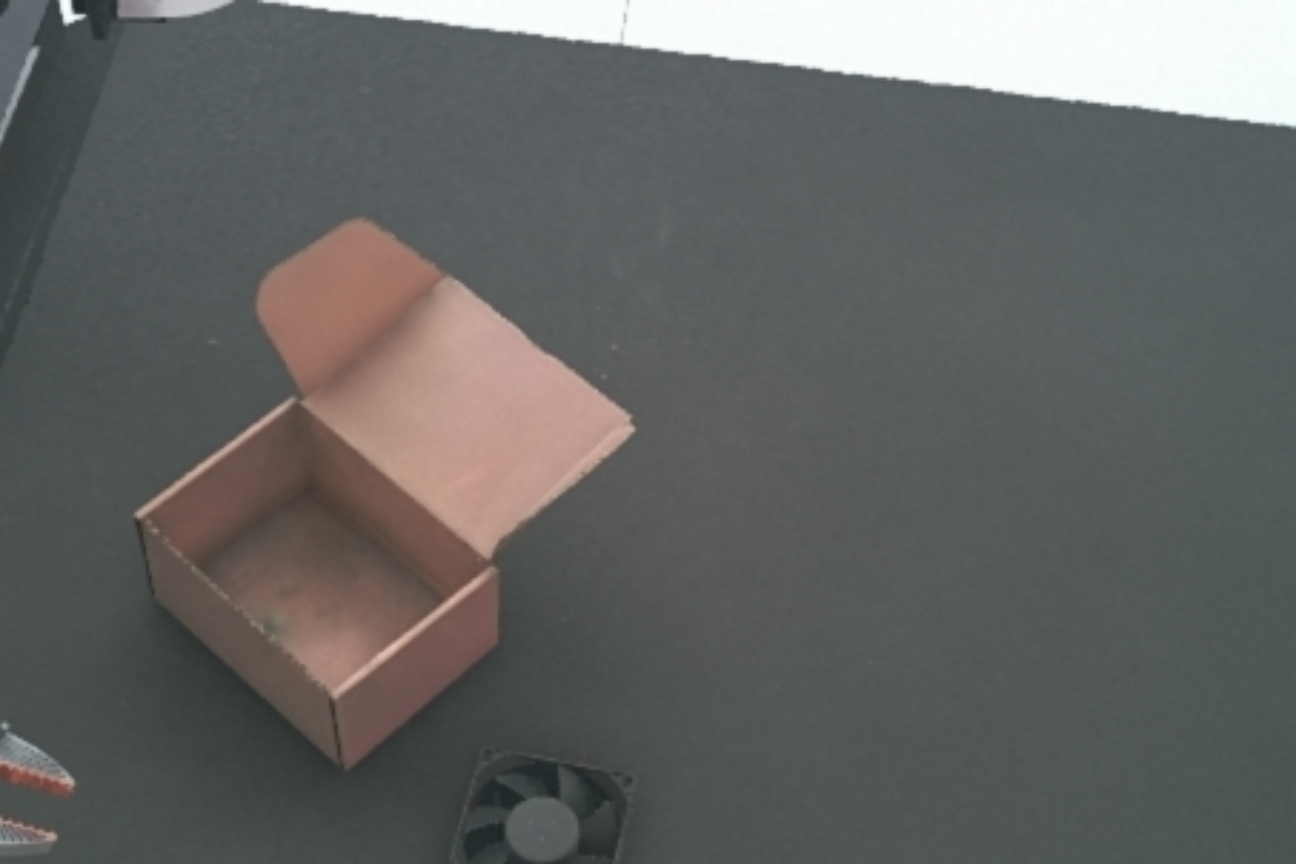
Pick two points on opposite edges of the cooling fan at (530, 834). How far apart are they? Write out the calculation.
True span ≈ 9.4 cm
Edges: (461, 817), (620, 857)
Span in pixels = sqrt((620 - 461)^2 + (857 - 817)^2) = 164 px
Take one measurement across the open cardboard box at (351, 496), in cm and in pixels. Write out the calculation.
True span ≈ 26.6 cm
Edges: (227, 663), (493, 309)
Span in pixels = sqrt((493 - 227)^2 + (663 - 309)^2) = 443 px
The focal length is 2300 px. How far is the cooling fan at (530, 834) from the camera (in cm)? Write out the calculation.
Distance = focal length * true span / span in pixels = 2300 * 9.4 / 164 = 131.8 cm
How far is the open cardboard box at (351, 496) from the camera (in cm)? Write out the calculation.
Distance = focal length * true span / span in pixels = 2300 * 26.6 / 443 = 138.1 cm
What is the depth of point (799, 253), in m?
1.60
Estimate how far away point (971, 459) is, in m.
1.51
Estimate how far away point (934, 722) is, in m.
1.39
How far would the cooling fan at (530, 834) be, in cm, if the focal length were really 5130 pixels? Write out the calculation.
Distance = focal length * true span / span in pixels = 5130 * 9.4 / 164 = 294.0 cm
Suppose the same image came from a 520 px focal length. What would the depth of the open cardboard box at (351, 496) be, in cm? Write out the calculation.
Distance = focal length * true span / span in pixels = 520 * 26.6 / 443 = 31.2 cm
